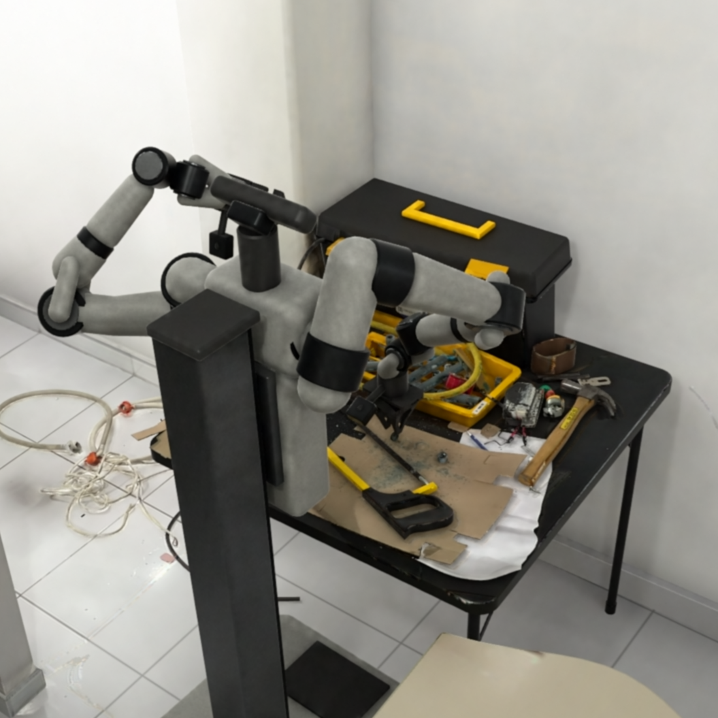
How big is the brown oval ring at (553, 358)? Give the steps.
Physical span ≈ 8.9 cm
Opposite edges: (531, 358), (574, 354)
Apparent span = √((574 - 531)² + (358 - 354)²) = 43 px
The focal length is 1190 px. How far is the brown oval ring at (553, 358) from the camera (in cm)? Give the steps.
Distance = focal length · physical span / apparent span = 1190 · 8.9 / 43 = 246.3 cm
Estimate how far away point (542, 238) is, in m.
2.388
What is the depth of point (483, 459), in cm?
221.4
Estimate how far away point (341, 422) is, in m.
2.342
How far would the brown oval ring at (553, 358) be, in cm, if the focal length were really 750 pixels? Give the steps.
Distance = focal length · physical span / apparent span = 750 · 8.9 / 43 = 155.2 cm
